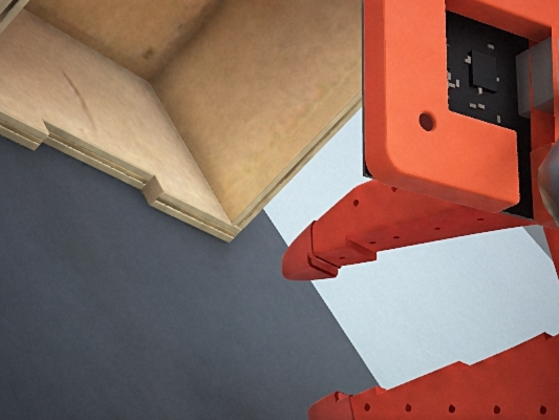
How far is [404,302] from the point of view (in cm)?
52.4

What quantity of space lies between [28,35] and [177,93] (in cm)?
6.3

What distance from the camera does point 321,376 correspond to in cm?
38.1

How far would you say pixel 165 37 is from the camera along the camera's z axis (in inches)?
16.42

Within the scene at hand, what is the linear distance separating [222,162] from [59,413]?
15.8 centimetres

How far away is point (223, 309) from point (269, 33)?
0.09m

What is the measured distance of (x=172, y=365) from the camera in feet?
1.01

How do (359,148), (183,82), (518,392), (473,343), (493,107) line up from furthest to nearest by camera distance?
(359,148), (473,343), (183,82), (518,392), (493,107)

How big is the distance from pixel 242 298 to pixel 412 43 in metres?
0.19

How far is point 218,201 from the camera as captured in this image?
39.7cm

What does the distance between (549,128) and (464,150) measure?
2.5cm

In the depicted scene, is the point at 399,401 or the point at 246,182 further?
the point at 246,182

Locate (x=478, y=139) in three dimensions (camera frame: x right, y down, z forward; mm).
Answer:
(29, -10, 195)

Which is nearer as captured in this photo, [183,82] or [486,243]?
[183,82]

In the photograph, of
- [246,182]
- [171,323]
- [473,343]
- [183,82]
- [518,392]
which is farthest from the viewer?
[473,343]

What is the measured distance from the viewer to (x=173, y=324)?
32.5 centimetres

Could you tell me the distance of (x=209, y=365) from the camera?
32.4 cm

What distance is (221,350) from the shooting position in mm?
337

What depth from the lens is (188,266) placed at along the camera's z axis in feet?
1.18

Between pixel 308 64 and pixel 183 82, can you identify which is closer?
pixel 308 64

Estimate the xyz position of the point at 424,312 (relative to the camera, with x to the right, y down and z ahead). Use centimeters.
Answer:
(5.8, 4.1, 53.8)

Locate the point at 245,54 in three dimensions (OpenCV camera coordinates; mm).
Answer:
(-10, -48, 408)

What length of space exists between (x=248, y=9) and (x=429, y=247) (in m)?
0.25
